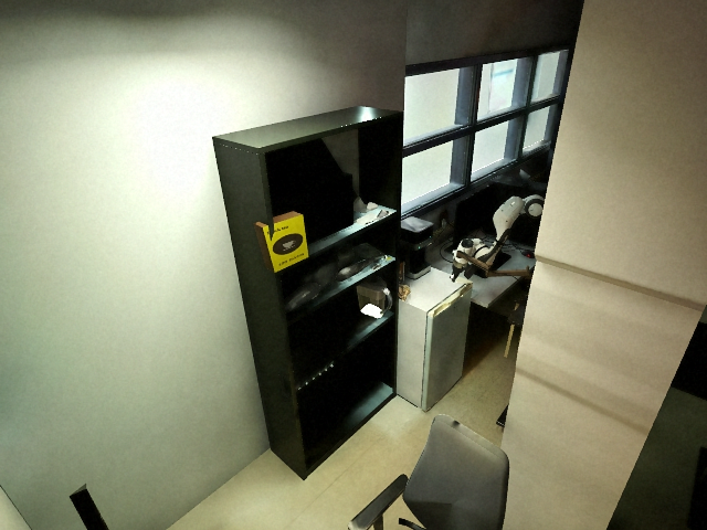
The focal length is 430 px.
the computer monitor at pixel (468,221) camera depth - 334 cm
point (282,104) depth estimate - 198 cm
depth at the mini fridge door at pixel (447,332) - 280 cm
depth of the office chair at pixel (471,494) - 153 cm
